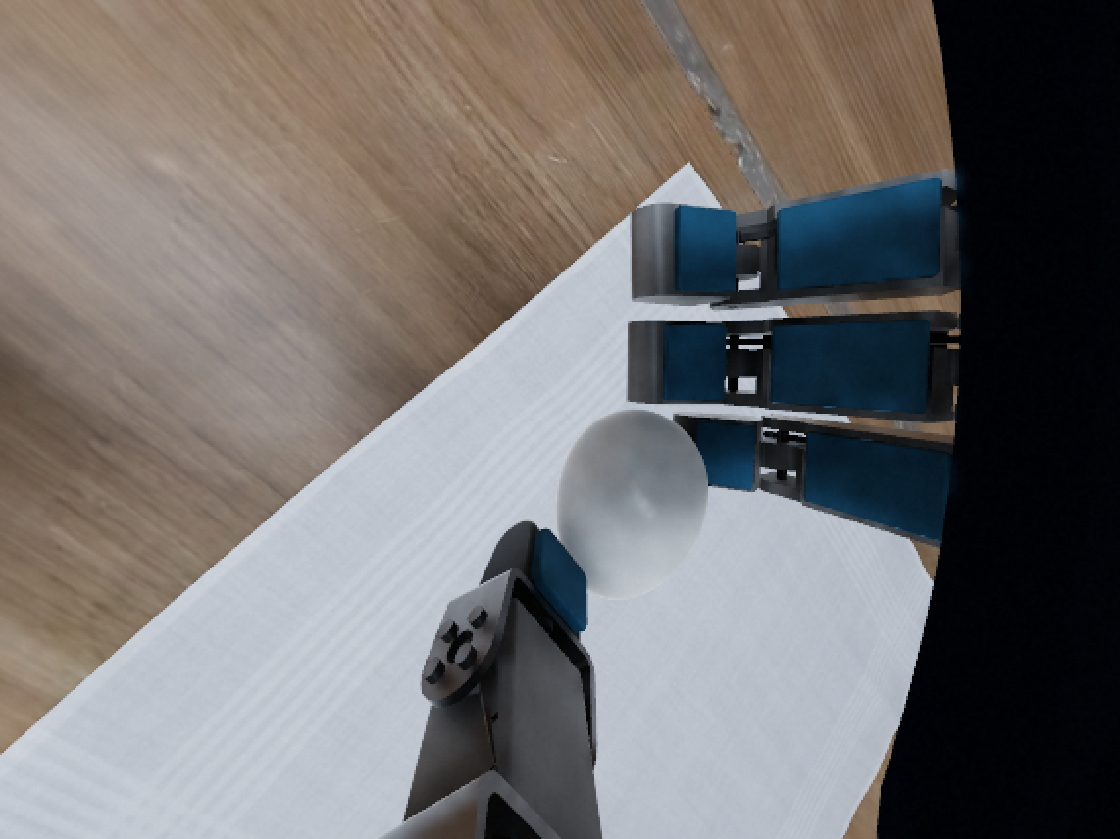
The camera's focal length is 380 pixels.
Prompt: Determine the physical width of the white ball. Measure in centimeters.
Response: 4.5

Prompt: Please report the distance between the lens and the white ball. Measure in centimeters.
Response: 10.4

